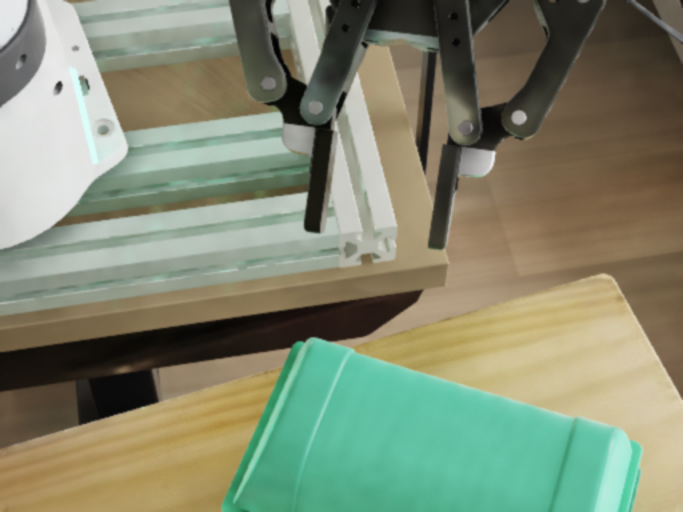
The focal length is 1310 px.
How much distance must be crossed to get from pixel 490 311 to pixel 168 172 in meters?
0.341

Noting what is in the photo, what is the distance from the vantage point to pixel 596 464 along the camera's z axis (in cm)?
43.9

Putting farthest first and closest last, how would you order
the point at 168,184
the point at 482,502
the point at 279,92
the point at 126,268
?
the point at 168,184, the point at 126,268, the point at 279,92, the point at 482,502

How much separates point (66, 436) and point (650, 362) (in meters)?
0.258

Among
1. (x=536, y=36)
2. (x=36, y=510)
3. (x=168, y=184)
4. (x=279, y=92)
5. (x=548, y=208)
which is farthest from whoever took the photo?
(x=536, y=36)

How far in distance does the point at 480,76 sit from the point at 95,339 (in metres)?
1.221

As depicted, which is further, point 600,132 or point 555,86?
point 600,132

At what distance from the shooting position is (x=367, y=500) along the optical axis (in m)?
0.439

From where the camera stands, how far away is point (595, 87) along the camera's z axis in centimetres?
198.0

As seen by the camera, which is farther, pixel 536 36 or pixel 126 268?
pixel 536 36

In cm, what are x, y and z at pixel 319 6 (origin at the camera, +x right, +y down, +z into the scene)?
(-1.6, -18.4, 96.2)

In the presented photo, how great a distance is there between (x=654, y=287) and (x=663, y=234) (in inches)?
3.69

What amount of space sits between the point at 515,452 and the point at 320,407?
6.8cm

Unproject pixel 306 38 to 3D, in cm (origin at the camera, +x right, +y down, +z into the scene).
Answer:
(-2.5, -15.7, 94.0)

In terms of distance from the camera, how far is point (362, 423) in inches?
17.67

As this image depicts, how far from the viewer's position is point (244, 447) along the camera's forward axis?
555 millimetres

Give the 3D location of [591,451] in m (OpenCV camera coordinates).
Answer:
(0.085, 0.066, 0.442)

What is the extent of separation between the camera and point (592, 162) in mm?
1893

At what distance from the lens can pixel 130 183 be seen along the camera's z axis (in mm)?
874

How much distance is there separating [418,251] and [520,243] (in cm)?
94.9

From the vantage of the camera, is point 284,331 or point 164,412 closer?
point 164,412

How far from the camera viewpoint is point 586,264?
178.6cm

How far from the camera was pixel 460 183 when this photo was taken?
1868mm
